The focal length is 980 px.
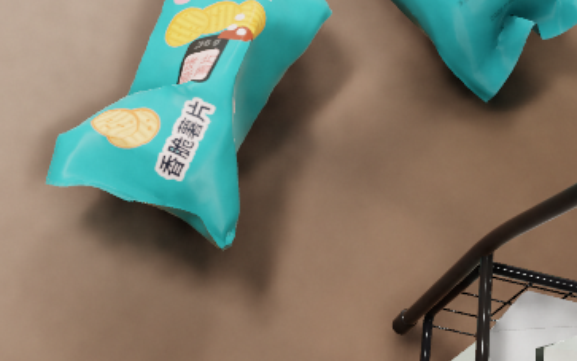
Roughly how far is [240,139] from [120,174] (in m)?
0.053

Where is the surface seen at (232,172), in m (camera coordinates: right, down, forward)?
(-0.017, -0.002, 0.302)

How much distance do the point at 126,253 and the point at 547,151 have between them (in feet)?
0.561

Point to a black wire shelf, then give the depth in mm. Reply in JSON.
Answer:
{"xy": [453, 287], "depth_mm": 290}

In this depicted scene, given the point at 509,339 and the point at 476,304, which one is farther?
the point at 476,304

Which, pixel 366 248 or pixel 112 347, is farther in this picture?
pixel 366 248

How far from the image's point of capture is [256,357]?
1.006ft

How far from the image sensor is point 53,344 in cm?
29.1

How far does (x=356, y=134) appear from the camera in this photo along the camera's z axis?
363 mm

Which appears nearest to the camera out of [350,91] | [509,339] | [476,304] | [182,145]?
[509,339]

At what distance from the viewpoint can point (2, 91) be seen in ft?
1.087

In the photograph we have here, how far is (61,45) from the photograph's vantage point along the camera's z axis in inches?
13.69

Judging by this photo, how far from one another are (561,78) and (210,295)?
182 mm

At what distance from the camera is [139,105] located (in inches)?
12.00

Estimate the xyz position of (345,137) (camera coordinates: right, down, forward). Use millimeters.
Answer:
(21, -16, 360)

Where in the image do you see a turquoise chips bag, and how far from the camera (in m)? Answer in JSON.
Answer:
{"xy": [156, 143], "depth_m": 0.295}

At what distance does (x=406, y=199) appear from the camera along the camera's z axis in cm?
35.3

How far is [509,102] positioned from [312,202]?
0.100m

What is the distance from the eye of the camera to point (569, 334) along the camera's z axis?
0.924 ft
